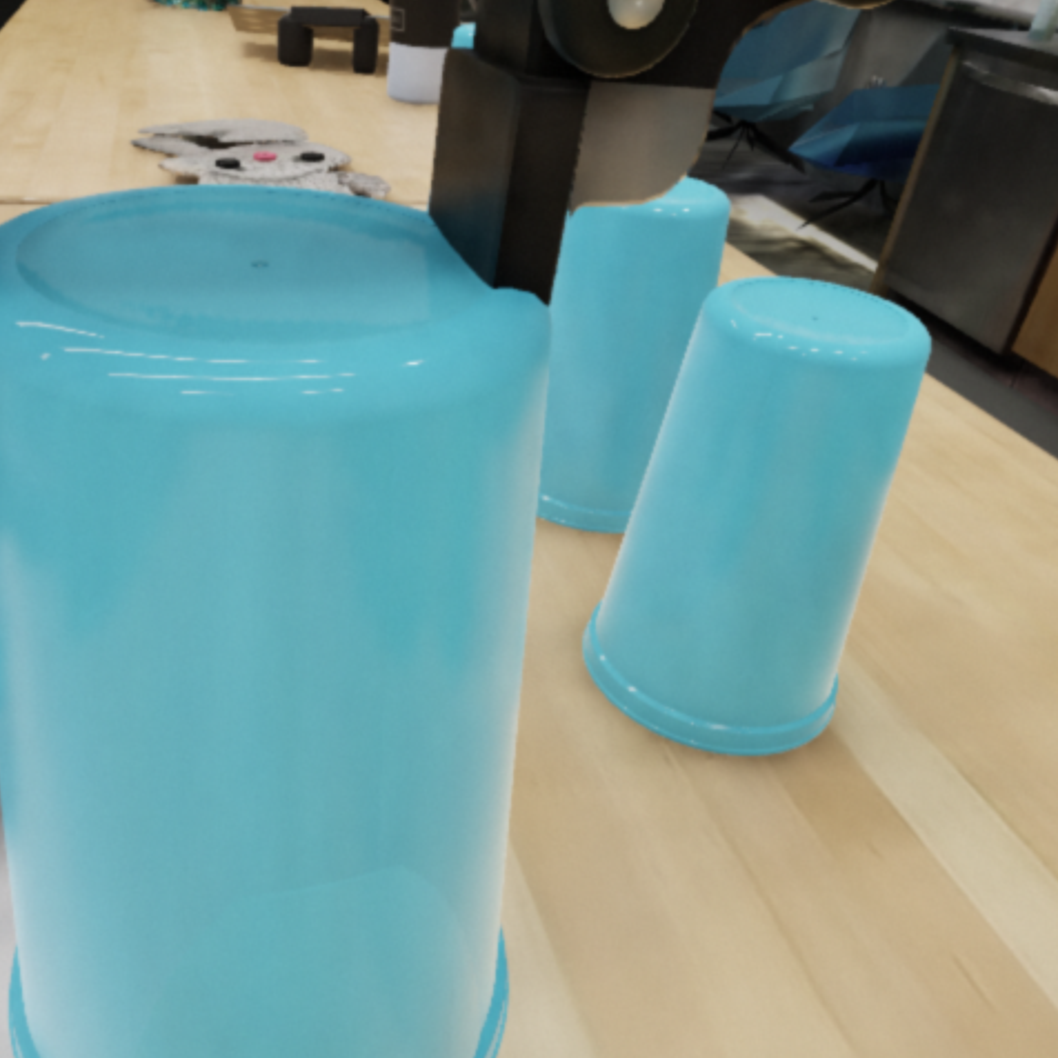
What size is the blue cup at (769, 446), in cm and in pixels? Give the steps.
True size ≈ 12.8 cm
Edges: (689, 746), (814, 280)
Size in the image = √((814 − 689)² + (746 − 280)²) = 482 px
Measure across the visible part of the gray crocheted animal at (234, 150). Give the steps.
True size ≈ 18.0 cm
Edges: (131, 142), (350, 161)
Size in the image = √((350 − 131)² + (161 − 142)²) = 220 px
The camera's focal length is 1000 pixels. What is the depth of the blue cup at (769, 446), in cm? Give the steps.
Distance = focal length × true size / size in the image = 1000 × 12.8 / 482 = 26.6 cm
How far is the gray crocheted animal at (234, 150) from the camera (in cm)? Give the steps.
Distance = focal length × true size / size in the image = 1000 × 18.0 / 220 = 81.8 cm
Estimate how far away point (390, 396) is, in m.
0.074
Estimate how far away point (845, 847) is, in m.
0.254
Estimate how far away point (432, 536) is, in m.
0.083
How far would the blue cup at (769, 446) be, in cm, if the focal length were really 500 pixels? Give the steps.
Distance = focal length × true size / size in the image = 500 × 12.8 / 482 = 13.3 cm
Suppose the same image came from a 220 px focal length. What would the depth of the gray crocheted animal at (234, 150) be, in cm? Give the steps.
Distance = focal length × true size / size in the image = 220 × 18.0 / 220 = 18.0 cm
